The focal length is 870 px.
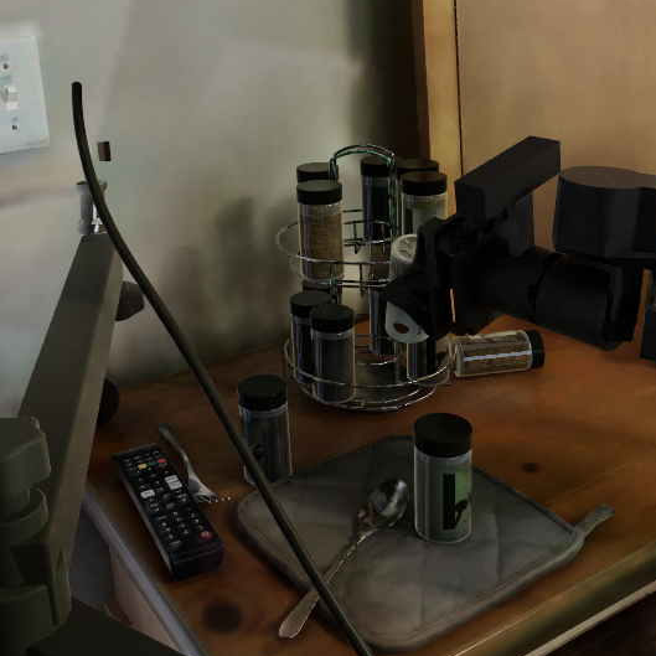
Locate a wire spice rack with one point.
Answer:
(377, 381)

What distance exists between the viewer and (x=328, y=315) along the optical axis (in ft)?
2.83

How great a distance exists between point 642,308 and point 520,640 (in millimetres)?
596

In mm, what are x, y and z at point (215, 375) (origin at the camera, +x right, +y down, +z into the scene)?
(-130, 53, 995)

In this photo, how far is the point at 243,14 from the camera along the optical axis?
89.6cm

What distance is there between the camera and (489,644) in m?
0.63

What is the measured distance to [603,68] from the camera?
1.11 m

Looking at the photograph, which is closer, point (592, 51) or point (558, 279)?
point (558, 279)

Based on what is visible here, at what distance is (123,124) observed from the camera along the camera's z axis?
86.4 centimetres

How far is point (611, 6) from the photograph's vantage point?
1093 mm

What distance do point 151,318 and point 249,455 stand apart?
67.2 cm

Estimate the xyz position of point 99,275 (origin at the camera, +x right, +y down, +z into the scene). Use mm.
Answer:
(-98, -22, 366)

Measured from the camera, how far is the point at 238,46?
90.6 cm

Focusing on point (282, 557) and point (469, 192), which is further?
point (282, 557)

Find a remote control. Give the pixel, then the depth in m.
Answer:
(197,541), 0.686 m

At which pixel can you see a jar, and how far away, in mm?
(433, 492), 688 mm

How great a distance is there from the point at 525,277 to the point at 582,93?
0.56m

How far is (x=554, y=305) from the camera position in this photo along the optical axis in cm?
62.7

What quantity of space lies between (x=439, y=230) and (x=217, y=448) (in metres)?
0.33

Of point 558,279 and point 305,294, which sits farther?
point 305,294
